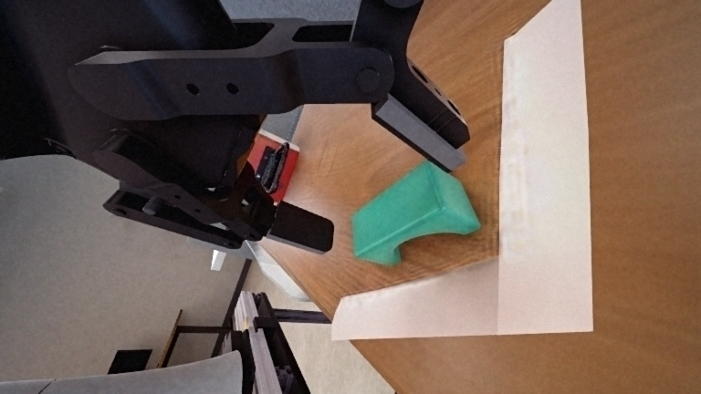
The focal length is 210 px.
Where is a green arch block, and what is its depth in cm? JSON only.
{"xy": [423, 191], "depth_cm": 9.3}
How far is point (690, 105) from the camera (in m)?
0.061
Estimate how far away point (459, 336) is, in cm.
9.0
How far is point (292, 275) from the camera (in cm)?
26.0
